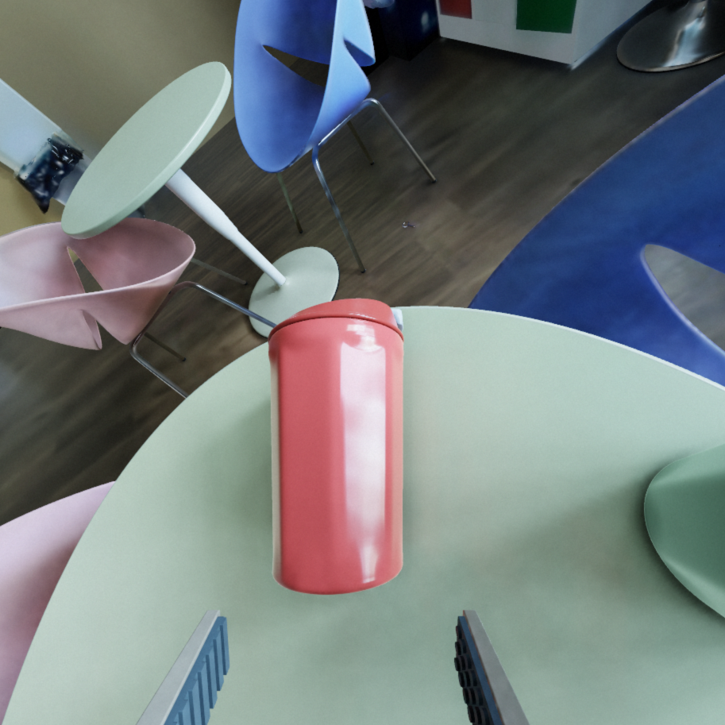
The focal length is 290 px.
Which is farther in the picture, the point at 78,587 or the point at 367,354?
the point at 78,587

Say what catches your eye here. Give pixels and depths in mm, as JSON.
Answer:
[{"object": "pink chair", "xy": [141, 284], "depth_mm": 744}, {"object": "blue chair", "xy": [325, 17], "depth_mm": 924}, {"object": "red tumbler", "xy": [314, 490], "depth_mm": 131}]

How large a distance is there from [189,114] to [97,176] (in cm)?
36.4

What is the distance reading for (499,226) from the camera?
1022mm

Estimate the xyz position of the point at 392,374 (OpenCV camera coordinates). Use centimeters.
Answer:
(1.7, 0.6, 15.9)

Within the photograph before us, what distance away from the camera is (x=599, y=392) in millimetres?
161

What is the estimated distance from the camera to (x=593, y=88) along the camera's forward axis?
108.2 centimetres

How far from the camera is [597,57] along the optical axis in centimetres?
112.9

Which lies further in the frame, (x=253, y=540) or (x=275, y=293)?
(x=275, y=293)

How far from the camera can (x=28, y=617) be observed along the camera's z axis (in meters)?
0.407

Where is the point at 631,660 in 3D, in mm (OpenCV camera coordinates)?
(113, 125, 122)

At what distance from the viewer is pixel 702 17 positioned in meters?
0.942

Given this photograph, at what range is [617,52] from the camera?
3.571ft

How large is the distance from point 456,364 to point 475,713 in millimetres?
156

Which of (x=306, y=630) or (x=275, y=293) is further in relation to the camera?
(x=275, y=293)

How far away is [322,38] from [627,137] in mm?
1083

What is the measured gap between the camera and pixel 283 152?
100.1 cm

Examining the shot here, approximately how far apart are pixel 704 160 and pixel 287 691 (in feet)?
1.519
